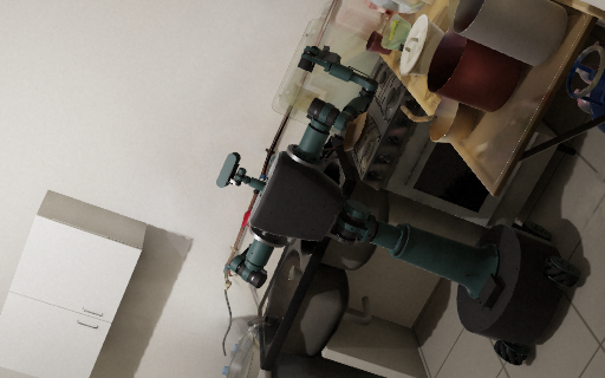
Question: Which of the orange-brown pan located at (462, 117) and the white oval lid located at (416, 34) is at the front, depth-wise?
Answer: The orange-brown pan

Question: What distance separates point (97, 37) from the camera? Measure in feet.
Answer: Roughly 12.5 feet

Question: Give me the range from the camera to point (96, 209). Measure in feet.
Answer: Roughly 13.5 feet

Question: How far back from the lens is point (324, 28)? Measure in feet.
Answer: Roughly 12.6 feet

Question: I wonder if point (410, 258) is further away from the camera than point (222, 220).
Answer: Nope

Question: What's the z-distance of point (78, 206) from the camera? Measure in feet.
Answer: Roughly 13.4 feet

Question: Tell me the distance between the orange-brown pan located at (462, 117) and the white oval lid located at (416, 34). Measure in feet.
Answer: Roughly 2.3 feet

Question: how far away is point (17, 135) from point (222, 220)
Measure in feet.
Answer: Roughly 3.6 feet

